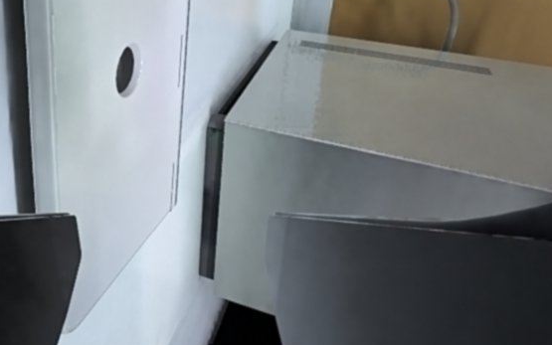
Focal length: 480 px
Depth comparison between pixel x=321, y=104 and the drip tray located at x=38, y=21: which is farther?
Pixel x=321, y=104

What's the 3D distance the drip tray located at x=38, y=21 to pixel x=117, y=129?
2.3 inches

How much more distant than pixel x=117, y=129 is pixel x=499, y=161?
7.1 inches

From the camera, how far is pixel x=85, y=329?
9.4 inches

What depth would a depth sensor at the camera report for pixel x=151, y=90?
7.3 inches

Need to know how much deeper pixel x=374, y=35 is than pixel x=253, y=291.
9.3 inches

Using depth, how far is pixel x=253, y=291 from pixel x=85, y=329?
8.2 inches

